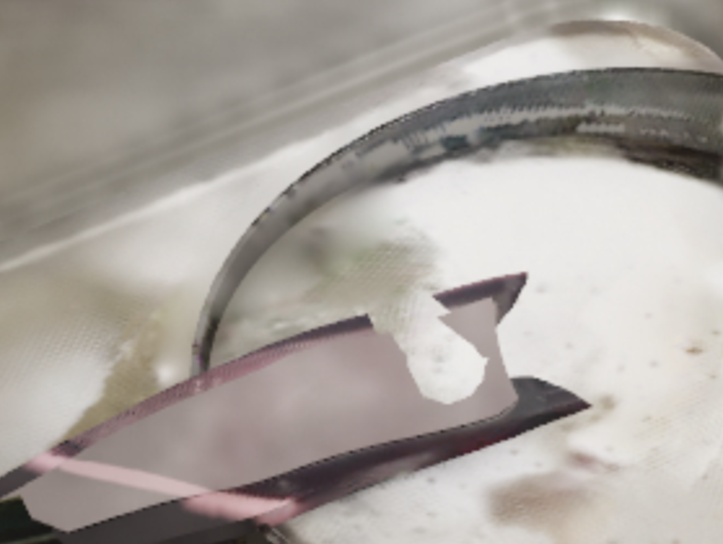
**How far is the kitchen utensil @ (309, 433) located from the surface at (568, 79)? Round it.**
Around 21cm.

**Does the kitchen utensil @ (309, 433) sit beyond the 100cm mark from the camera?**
no

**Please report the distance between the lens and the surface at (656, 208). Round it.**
It's about 76cm away.

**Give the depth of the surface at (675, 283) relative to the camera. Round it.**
The depth is 72cm.

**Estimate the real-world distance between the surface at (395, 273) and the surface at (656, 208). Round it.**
They're about 11cm apart.

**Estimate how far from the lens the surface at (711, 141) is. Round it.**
79cm.

